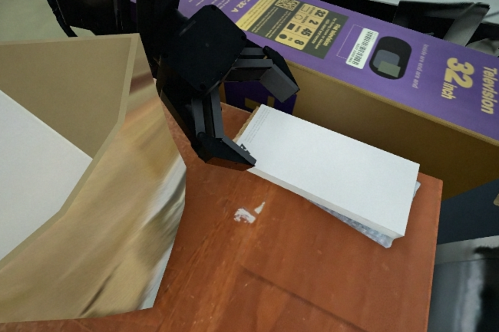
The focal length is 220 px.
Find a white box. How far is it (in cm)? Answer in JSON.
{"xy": [280, 158], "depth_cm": 23.3}
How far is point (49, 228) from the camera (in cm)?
9.0
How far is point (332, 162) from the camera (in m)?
0.229
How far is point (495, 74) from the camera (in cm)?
25.0
